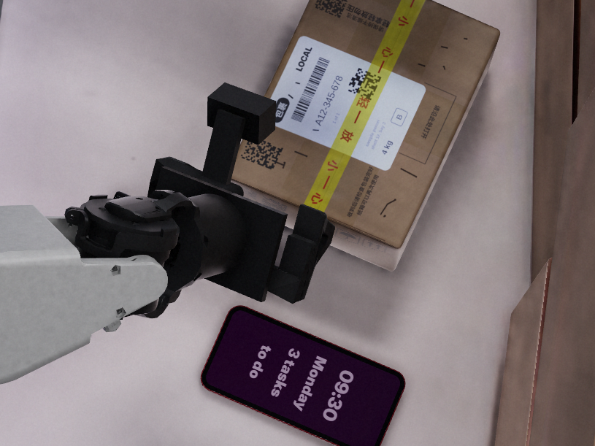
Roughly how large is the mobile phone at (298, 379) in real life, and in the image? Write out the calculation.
Physical size: about 15.7 cm
Edge pixels: (214, 343), (391, 419)
Size in the image = sqrt((391 - 214)^2 + (419 - 343)^2) = 193 px
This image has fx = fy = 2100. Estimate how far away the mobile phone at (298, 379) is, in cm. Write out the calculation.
Distance = focal length * physical size / size in the image = 2100 * 15.7 / 193 = 170.8 cm
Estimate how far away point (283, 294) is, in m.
1.471
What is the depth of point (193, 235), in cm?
140.7
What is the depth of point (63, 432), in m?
1.725
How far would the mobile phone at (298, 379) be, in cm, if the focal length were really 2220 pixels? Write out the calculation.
Distance = focal length * physical size / size in the image = 2220 * 15.7 / 193 = 180.6 cm
